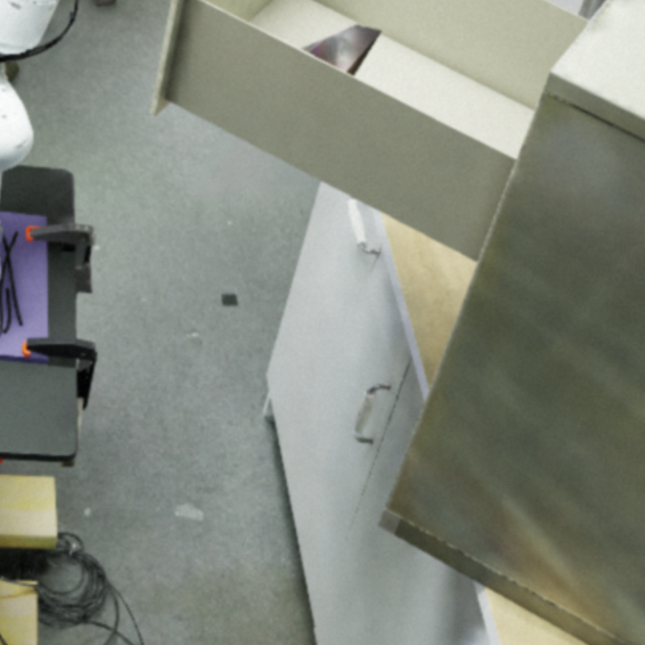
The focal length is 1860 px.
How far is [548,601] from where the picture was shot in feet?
7.888

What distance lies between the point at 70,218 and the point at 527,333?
1017 millimetres

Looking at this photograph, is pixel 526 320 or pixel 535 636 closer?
pixel 526 320

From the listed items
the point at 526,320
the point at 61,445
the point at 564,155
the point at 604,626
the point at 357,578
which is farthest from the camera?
the point at 357,578

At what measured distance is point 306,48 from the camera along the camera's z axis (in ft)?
7.450

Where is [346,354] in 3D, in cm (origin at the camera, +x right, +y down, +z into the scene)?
(4.1, 5.4, 317.7)

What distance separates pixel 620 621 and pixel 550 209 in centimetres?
60.7

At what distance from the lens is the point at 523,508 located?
7.649ft

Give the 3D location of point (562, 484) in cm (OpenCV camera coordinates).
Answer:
(29.4, 19.8, 227.6)

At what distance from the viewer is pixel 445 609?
2656mm

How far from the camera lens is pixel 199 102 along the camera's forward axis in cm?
224.9

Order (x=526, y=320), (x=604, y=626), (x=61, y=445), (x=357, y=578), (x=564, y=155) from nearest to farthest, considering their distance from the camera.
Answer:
(x=564, y=155)
(x=526, y=320)
(x=604, y=626)
(x=61, y=445)
(x=357, y=578)

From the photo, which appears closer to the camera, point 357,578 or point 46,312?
point 46,312

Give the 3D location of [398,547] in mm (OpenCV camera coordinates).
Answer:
(118, 346, 2867)

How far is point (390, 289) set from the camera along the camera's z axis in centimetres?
293.7

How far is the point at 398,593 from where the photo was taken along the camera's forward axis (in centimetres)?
286.0

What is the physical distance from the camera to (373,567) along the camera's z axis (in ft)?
9.810

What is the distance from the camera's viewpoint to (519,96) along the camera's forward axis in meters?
2.411

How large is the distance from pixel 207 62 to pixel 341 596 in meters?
1.238

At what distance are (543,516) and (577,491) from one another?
72mm

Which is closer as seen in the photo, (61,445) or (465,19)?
(465,19)

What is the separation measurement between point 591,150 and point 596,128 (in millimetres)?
29

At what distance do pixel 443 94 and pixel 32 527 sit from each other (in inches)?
52.42
